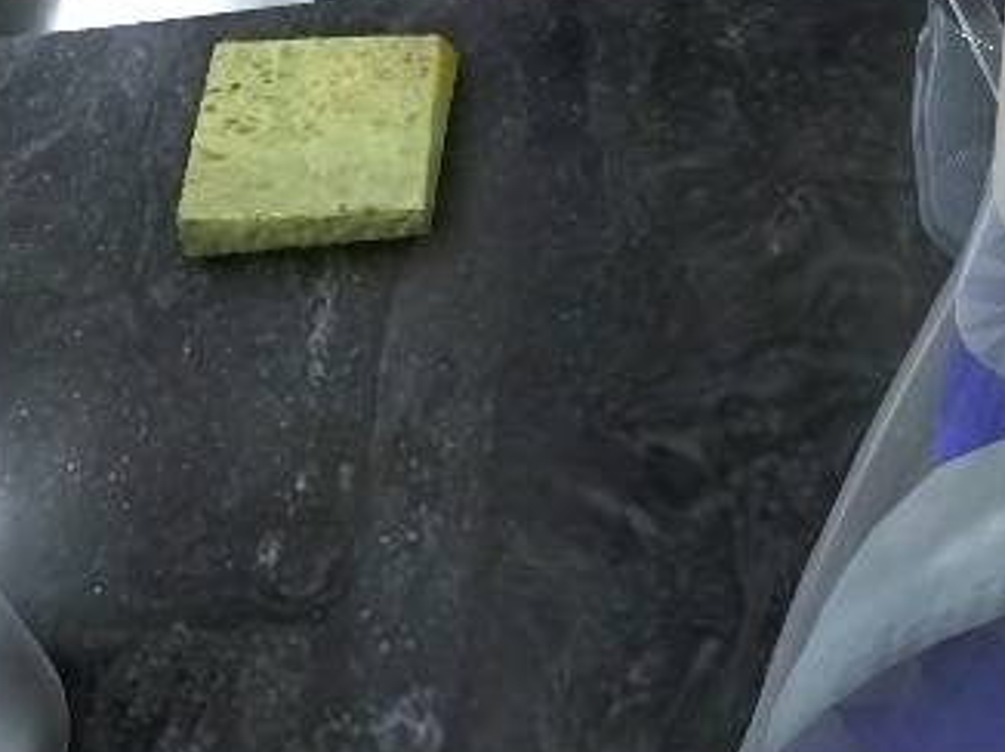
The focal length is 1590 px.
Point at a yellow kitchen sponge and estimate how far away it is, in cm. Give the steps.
Pixel: (257, 137)
Endpoints: (191, 151), (443, 136)
Size in pixels = √((443 - 191)² + (151 - 136)²) = 252 px
True size ≈ 7.6 cm
Depth = focal length · true size / size in pixels = 1590 · 7.6 / 252 = 48.0 cm
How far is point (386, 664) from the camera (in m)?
0.375
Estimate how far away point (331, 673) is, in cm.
37.5
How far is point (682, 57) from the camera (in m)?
0.508
